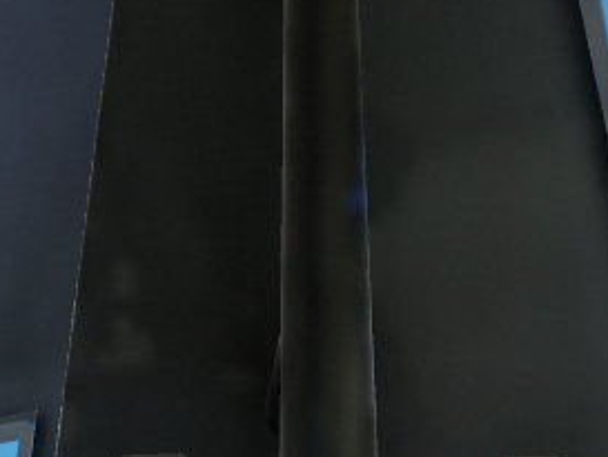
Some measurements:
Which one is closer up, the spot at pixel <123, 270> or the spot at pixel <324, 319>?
the spot at pixel <324, 319>
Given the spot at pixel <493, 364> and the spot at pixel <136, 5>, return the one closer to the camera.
the spot at pixel <493, 364>
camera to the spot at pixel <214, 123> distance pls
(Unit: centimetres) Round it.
approximately 21 centimeters
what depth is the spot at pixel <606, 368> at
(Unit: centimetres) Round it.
approximately 18 centimeters
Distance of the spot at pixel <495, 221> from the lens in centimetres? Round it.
approximately 20 centimeters
